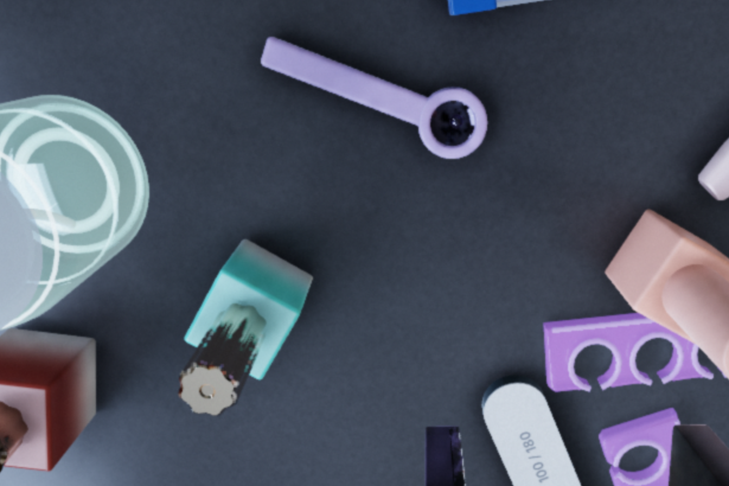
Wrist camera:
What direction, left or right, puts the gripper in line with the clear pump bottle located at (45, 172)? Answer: Left
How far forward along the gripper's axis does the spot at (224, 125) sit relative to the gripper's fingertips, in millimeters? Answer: 106 millimeters
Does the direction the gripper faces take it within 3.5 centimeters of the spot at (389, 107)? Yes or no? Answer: No
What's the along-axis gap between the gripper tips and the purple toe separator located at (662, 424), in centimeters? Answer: 11.0 centimeters
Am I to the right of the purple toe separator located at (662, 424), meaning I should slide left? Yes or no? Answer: No
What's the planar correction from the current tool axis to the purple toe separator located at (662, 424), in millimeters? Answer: 55 millimeters to the right, 37 millimeters down
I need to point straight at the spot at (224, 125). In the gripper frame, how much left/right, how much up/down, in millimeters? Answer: 93 millimeters to the left, 65 millimeters up
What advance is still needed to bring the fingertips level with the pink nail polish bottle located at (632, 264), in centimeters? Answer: 9.4 centimeters
